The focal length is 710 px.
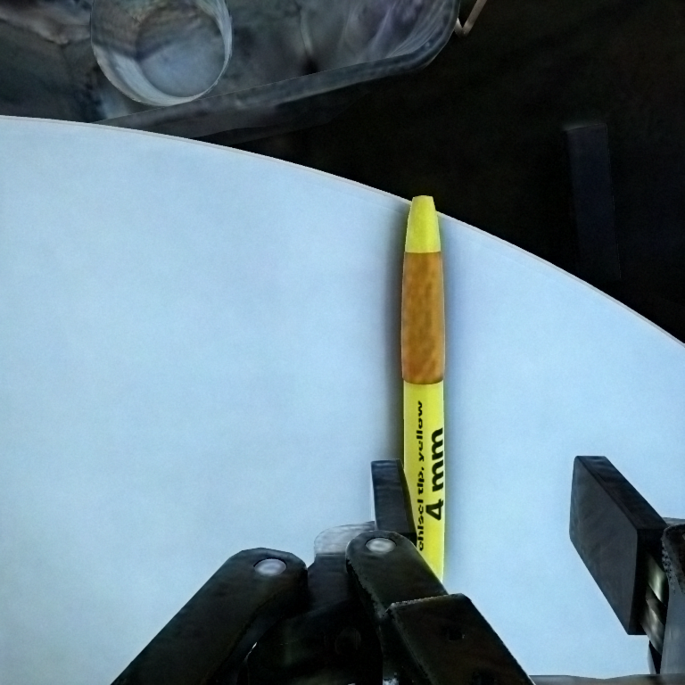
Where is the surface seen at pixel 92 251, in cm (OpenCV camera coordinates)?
(-6.9, -2.5, 19.6)

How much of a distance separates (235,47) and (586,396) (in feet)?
2.94

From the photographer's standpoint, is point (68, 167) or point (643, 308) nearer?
point (68, 167)

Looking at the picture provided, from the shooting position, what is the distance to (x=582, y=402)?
0.684ft

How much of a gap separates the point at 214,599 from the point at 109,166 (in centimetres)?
12.9

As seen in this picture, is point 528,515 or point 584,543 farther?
point 528,515

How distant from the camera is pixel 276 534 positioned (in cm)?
21.7

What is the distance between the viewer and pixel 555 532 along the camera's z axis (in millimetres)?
218

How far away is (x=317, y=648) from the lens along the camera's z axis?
115 mm

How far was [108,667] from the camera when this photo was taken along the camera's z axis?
0.745 feet

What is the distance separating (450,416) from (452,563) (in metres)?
0.05

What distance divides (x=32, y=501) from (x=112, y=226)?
87 mm

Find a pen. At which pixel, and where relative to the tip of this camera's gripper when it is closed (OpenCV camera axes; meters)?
(422, 456), offset (-0.011, -0.003, 0.031)

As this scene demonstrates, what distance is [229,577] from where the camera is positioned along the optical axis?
0.363 ft

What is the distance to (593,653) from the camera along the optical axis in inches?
9.00

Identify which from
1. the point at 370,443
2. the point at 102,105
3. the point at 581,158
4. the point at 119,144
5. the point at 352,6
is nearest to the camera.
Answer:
the point at 119,144

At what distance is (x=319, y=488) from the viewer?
0.701 feet

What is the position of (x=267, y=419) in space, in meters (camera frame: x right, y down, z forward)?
(-0.022, 0.023, 0.208)
